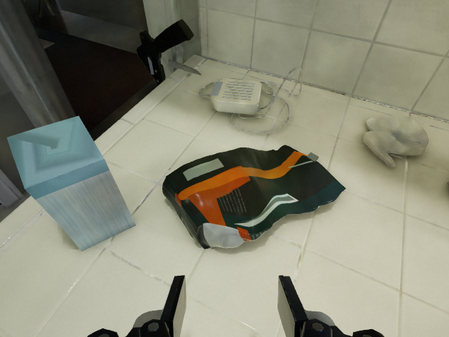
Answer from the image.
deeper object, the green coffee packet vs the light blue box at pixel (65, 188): the green coffee packet
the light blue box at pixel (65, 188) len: 15.2 cm
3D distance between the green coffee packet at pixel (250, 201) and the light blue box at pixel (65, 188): 19.5 cm
